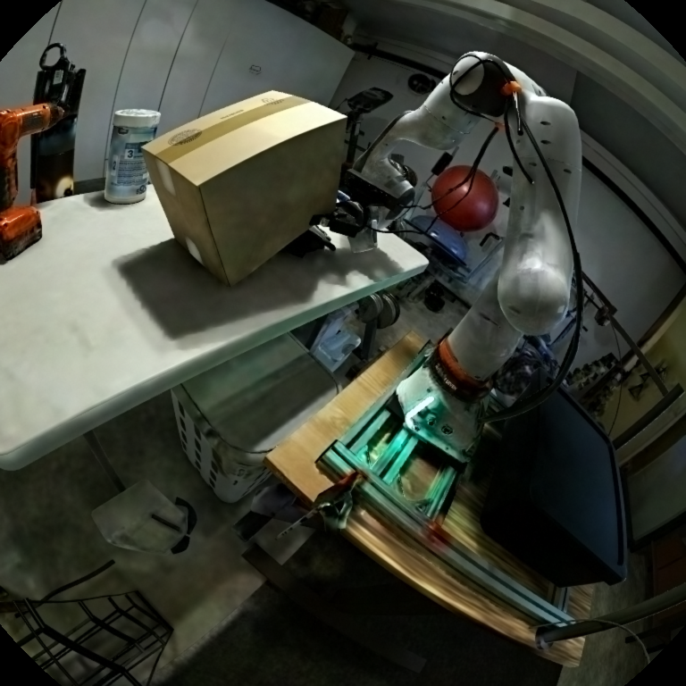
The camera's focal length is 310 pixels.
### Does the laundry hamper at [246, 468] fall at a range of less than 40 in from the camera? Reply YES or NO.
YES

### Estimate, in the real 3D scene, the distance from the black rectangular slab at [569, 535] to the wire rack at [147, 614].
40.9 in

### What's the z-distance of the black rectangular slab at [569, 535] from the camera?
12.7 in

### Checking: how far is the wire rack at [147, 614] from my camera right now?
19.4 in

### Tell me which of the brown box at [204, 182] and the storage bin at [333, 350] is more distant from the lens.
the storage bin

